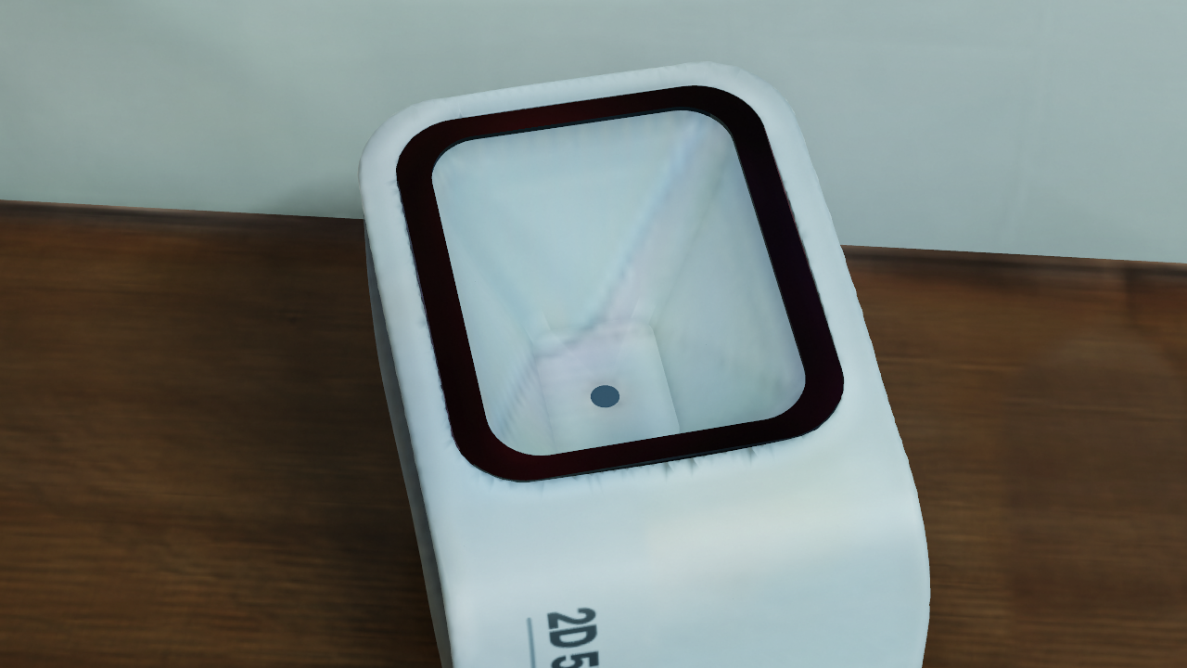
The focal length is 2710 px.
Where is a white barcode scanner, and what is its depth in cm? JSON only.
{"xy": [527, 281], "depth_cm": 54.2}
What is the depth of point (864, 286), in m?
0.63
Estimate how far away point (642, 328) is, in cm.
54.9
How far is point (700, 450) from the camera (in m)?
0.49
